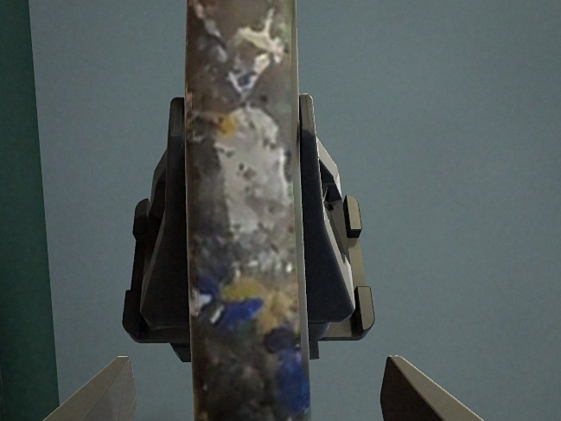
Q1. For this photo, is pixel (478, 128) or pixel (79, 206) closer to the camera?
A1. Pixel (79, 206)

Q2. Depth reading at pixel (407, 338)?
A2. 1.79 m

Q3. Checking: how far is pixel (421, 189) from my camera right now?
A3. 1.80 m

